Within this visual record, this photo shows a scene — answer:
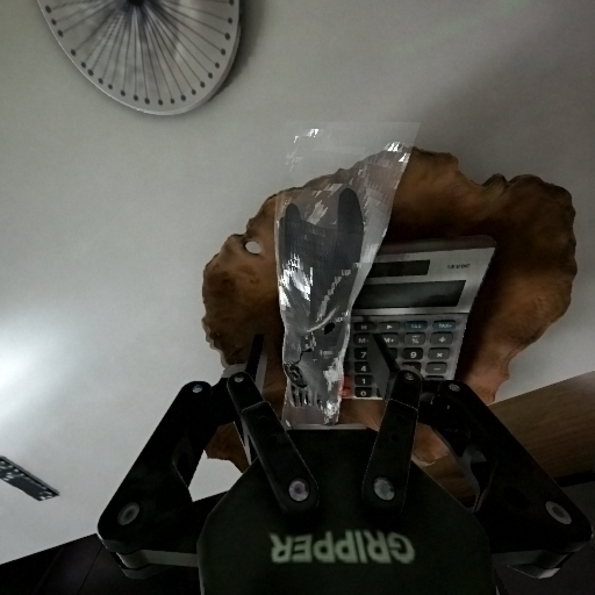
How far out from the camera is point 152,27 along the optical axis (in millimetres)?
133

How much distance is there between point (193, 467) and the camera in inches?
4.19

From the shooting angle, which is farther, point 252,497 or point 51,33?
point 51,33

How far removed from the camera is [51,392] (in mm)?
253

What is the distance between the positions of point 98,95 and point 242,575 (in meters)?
0.236

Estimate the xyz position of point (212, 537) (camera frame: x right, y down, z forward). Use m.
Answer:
(-0.024, 0.067, 0.070)

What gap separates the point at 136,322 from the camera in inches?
8.66

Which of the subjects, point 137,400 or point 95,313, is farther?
point 137,400

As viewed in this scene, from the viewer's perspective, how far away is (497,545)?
73 mm

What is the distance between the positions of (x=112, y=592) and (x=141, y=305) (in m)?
1.442

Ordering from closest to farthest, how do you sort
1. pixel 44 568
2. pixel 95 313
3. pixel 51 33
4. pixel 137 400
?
pixel 51 33, pixel 95 313, pixel 137 400, pixel 44 568

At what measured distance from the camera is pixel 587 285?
0.213m

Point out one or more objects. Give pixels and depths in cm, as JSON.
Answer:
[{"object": "black strip", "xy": [20, 484], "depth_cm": 31.4}, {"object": "clear plastic packet", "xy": [317, 286], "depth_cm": 13.0}]

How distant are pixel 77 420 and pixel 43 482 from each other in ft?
0.461

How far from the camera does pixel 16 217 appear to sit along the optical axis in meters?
0.181

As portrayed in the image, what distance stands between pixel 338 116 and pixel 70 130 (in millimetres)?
169

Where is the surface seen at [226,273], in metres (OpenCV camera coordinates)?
(-0.043, -0.014, 0.152)

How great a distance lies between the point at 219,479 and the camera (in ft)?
1.058
